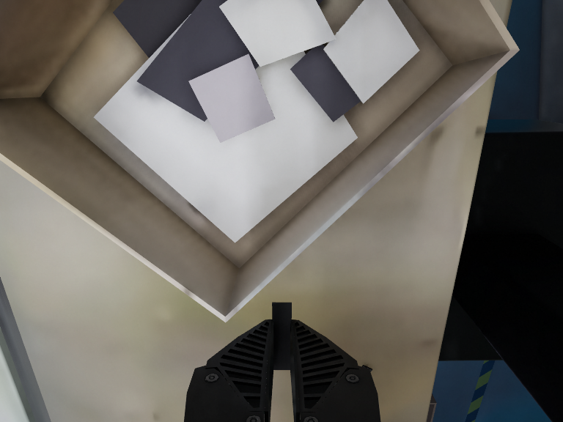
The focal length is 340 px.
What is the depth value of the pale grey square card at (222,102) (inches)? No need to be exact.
about 8 inches
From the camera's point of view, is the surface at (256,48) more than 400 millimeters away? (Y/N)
N
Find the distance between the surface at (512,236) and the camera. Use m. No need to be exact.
about 0.72 meters
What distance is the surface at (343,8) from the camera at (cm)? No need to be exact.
about 20 centimeters
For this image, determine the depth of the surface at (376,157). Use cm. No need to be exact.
about 19 centimeters
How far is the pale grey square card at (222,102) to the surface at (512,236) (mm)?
about 744 millimeters
